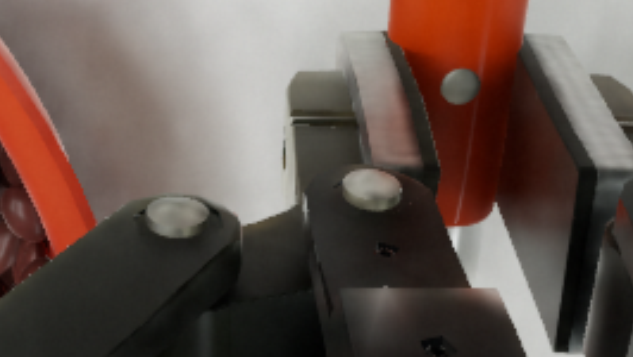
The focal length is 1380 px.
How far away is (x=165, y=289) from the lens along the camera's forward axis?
0.370ft

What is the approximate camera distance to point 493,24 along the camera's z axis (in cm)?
15.9

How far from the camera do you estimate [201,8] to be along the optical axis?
22.2cm

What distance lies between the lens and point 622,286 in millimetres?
132

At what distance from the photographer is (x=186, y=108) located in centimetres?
23.1

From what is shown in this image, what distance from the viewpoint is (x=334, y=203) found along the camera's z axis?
12.7 cm

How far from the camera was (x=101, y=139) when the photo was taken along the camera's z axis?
0.776ft

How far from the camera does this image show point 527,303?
0.779 ft
